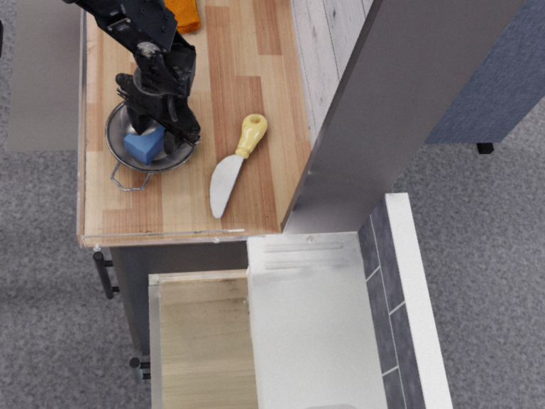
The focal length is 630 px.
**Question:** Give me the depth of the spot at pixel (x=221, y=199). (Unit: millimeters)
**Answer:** ~666mm

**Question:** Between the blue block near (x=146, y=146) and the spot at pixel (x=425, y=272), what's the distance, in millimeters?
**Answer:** ~849mm

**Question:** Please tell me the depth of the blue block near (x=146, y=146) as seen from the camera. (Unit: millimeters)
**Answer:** ~643mm

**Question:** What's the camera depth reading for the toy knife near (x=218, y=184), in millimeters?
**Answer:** ~673mm

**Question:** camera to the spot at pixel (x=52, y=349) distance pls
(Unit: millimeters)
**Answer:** ~1157mm

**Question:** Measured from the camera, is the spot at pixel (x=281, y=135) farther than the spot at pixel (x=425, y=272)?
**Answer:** No

